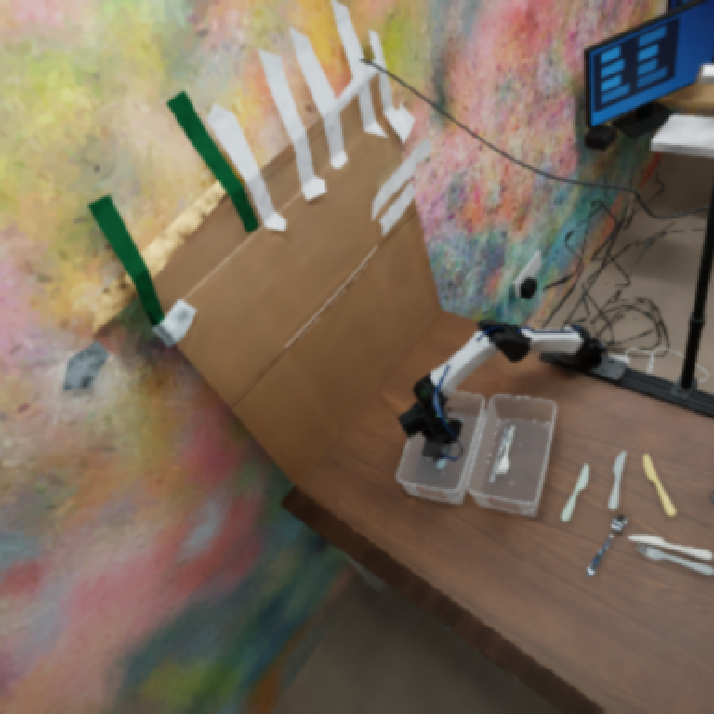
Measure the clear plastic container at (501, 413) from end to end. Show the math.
True size ≈ 32.5 cm
Edges: (500, 509), (522, 396)
Apparent size = sqrt((522 - 500)^2 + (509 - 396)^2) = 115 px
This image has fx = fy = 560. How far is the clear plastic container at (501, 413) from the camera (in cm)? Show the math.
Depth = focal length * true size / apparent size = 560 * 32.5 / 115 = 158.3 cm
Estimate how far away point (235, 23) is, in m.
1.12
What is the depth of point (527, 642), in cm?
126.6
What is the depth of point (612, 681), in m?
1.17
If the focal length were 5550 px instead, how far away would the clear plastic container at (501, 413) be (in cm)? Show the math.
Depth = focal length * true size / apparent size = 5550 * 32.5 / 115 = 1568.5 cm
